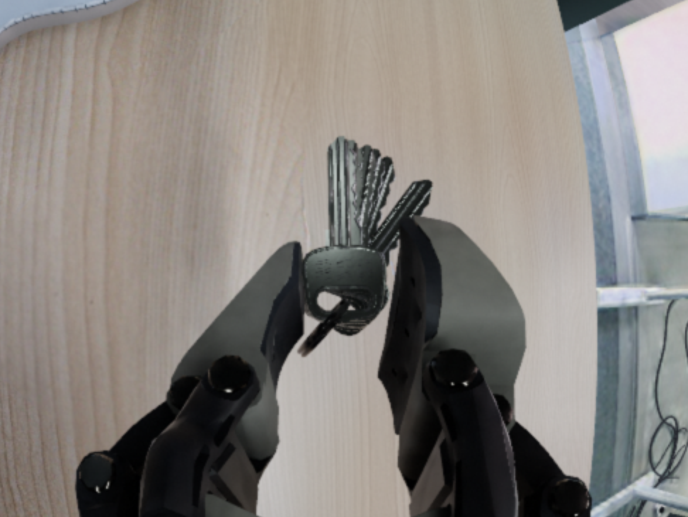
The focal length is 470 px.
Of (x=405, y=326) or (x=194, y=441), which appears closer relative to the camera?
(x=194, y=441)

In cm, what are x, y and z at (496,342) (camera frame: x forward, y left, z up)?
(8.2, -2.8, -1.5)

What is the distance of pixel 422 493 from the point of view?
3.34 inches

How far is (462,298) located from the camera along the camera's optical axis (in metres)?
0.082

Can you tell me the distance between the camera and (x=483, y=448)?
0.065 m

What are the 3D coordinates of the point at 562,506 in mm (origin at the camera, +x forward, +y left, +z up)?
(70, -38, -44)

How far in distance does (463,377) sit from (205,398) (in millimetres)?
44

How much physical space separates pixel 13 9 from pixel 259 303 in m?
0.218

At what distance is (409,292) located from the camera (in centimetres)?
10.2

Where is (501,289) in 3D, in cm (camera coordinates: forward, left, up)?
(8.3, -2.9, -0.6)

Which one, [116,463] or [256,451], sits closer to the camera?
[116,463]

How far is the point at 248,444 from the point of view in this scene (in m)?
0.094

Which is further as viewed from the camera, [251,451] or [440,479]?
[251,451]

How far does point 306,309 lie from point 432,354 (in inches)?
2.20

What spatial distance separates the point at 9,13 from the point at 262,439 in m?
0.240

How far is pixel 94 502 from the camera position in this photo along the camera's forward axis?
70 millimetres

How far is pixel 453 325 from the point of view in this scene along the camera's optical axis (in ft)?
0.269

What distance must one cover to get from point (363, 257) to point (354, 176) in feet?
0.077

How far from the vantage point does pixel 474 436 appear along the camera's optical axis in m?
0.067

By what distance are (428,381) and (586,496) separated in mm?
38

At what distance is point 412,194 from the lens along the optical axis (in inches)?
5.48
